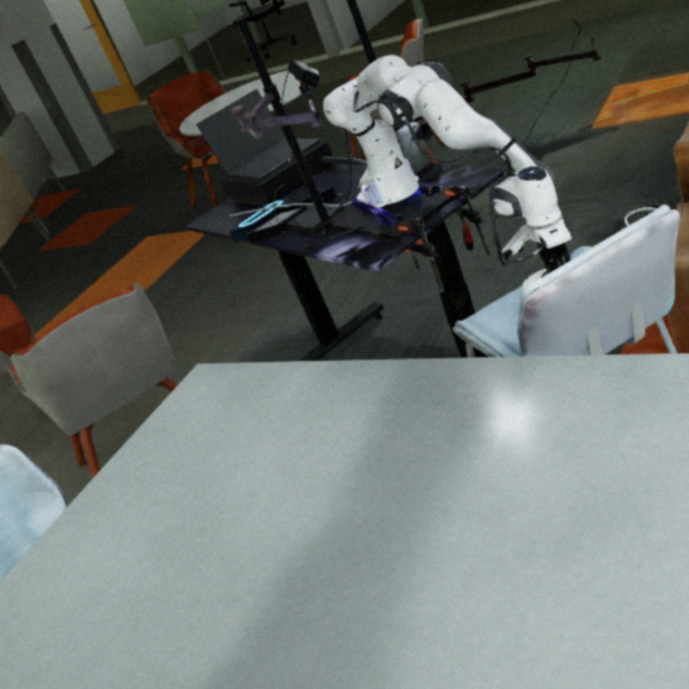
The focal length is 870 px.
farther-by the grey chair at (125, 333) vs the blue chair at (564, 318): 3.7ft
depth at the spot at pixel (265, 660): 4.1ft
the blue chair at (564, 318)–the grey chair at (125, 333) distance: 5.7ft
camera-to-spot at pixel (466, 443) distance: 4.9ft
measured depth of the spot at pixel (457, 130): 7.2ft
